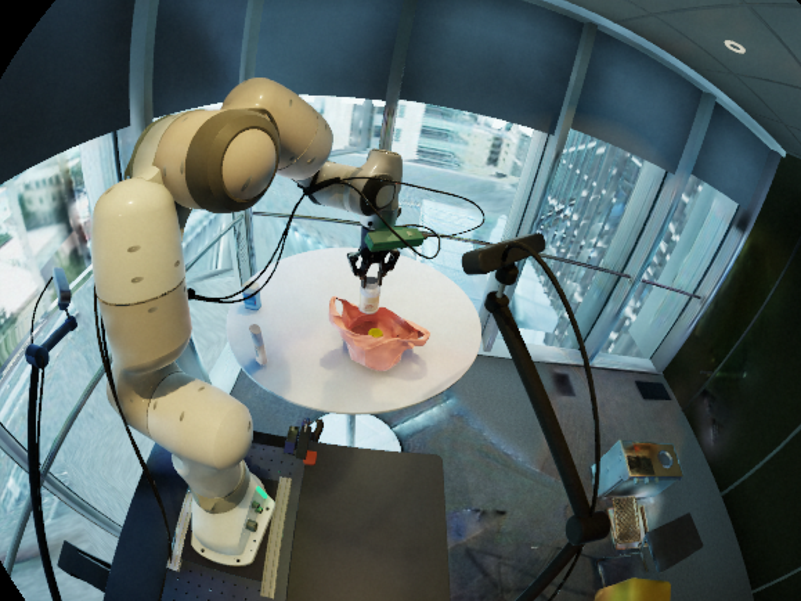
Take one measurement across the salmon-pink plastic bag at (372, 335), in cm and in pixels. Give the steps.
Physical span ≈ 23.6 cm
Endpoints: (328, 313), (403, 351)
Apparent span = √((403 - 328)² + (351 - 313)²) = 84 px
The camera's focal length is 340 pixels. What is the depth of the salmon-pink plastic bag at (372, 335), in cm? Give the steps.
Distance = focal length × physical span / apparent span = 340 × 23.6 / 84 = 95.5 cm
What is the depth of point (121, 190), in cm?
20.1
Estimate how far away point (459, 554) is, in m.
1.442
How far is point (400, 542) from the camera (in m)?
0.604
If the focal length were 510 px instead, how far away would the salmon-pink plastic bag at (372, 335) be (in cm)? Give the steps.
Distance = focal length × physical span / apparent span = 510 × 23.6 / 84 = 143.3 cm
